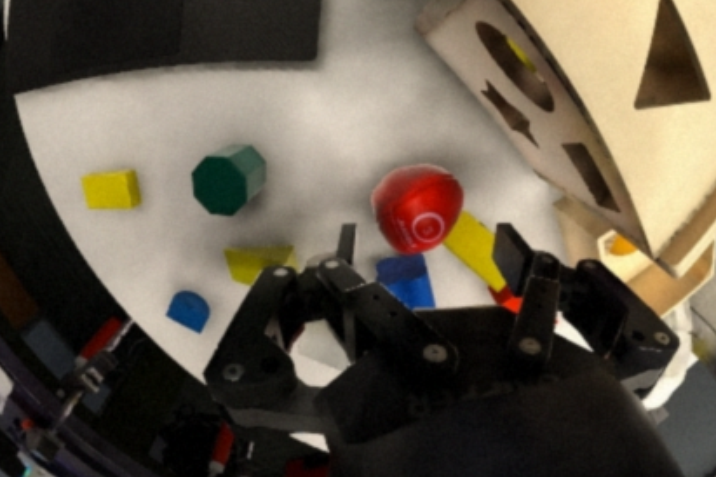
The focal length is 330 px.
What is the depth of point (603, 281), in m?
0.104
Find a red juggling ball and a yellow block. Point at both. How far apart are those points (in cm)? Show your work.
Red juggling ball: at (424, 223), depth ≈ 17.9 cm
Yellow block: at (103, 197), depth ≈ 21.1 cm
Offset in the image plane ≈ 25.4 cm
Depth offset = 21.1 - 17.9 = 3.2 cm
Distance = √(offset in the image plane² + depth offset²) = √(25.4² + 3.2²) = 25.6 cm
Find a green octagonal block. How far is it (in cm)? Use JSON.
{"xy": [230, 171], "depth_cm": 18.0}
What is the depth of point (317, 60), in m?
0.196
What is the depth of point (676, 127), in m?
0.083
